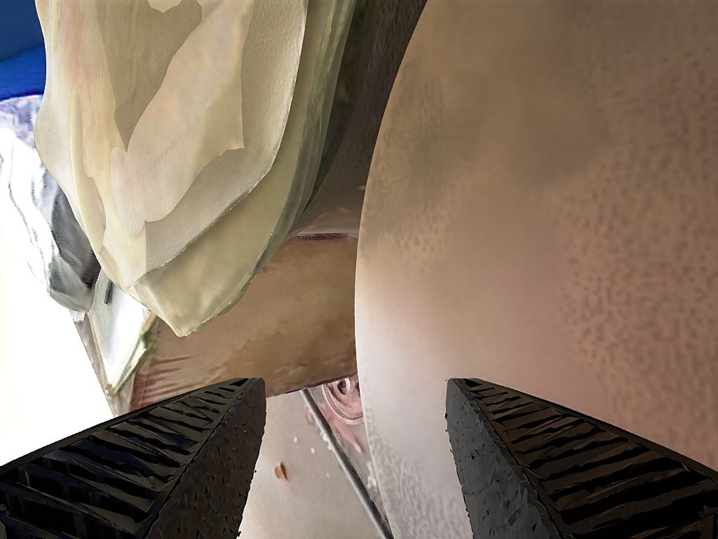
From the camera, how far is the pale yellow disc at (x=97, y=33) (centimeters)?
32.5 cm from the camera.
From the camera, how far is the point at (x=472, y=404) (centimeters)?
8.9 cm from the camera.
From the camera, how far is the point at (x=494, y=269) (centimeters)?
16.9 cm from the camera.
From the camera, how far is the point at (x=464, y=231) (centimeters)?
17.7 cm from the camera.
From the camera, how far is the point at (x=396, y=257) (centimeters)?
20.4 cm from the camera.
